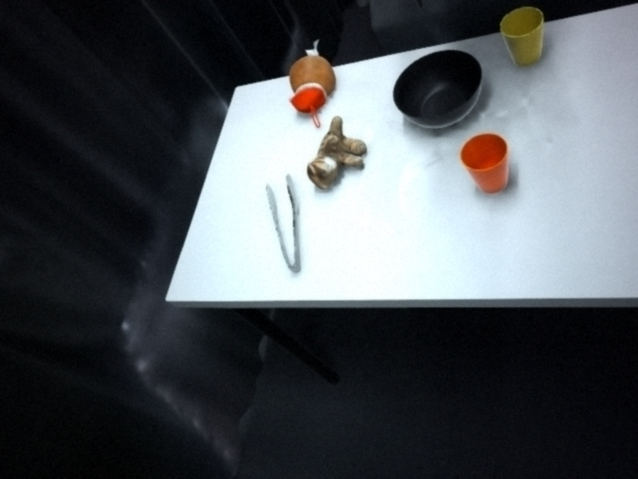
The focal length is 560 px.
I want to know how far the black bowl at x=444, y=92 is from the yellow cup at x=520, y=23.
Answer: Approximately 0.6 ft
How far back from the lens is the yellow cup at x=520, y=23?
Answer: Approximately 3.5 ft
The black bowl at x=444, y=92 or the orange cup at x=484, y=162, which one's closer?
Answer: The orange cup
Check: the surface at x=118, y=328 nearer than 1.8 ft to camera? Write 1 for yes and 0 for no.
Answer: 0
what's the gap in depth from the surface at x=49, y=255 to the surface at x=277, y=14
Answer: Approximately 2.9 ft
